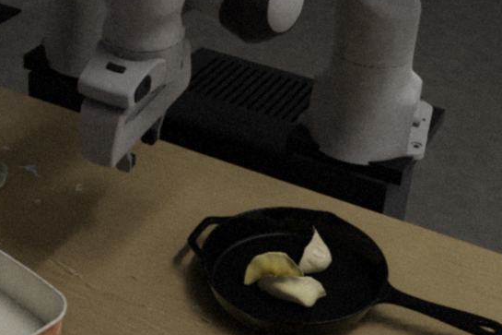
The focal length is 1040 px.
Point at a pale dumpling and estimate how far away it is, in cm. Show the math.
Position in the image: (297, 285)
Opposite edges: (262, 278), (322, 296)
Apparent size = sqrt((322 - 262)^2 + (296 - 278)^2) = 63 px
Actual size: about 7.1 cm
Depth = focal length * actual size / apparent size = 1040 * 7.1 / 63 = 117.2 cm
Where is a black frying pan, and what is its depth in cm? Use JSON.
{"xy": [230, 254], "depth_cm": 123.6}
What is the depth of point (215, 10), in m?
1.10
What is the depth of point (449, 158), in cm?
291.6
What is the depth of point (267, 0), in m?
1.06
